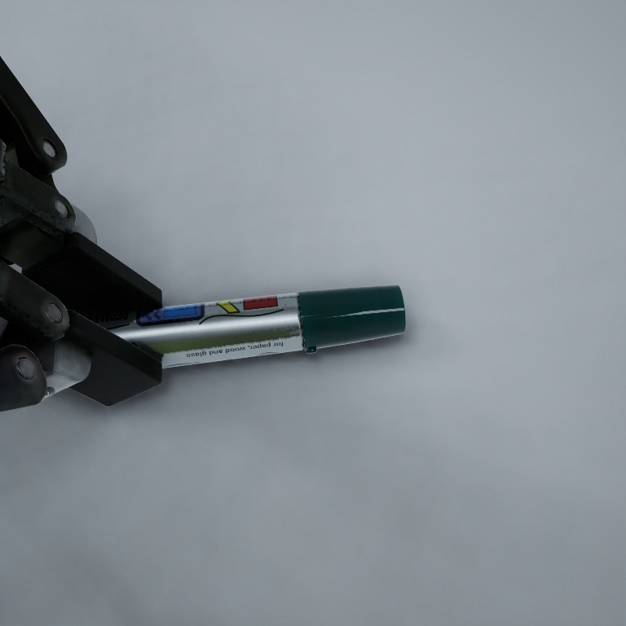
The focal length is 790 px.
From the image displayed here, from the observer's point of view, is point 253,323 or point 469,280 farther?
point 469,280

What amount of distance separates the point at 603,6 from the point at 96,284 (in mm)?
243

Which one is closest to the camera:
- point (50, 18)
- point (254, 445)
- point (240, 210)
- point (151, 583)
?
point (151, 583)

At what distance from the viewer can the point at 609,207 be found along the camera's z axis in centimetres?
26.8

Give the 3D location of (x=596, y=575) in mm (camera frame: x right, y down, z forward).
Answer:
(72, 67, 200)

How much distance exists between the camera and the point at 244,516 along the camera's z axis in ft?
0.70

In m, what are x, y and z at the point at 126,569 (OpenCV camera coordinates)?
(-0.049, 0.067, 0.206)

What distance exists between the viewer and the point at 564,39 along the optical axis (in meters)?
0.32

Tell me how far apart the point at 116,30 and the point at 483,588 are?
0.26 meters

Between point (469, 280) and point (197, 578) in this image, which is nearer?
point (197, 578)

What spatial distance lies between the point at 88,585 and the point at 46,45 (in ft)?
0.75

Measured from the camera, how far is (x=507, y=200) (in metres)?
0.27

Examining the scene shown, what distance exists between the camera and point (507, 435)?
222 millimetres

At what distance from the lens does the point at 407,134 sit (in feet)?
0.96

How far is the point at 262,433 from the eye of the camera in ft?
0.74

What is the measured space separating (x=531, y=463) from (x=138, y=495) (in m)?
0.11

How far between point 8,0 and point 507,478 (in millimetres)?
294

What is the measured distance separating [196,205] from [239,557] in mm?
125

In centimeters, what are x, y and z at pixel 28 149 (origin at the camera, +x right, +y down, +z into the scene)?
(-7.5, -4.3, 20.8)

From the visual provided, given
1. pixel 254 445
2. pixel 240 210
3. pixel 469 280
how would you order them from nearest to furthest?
pixel 254 445 → pixel 469 280 → pixel 240 210

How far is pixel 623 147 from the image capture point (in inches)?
11.15

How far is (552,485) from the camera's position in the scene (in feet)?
0.70

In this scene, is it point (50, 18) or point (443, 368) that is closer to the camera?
point (443, 368)
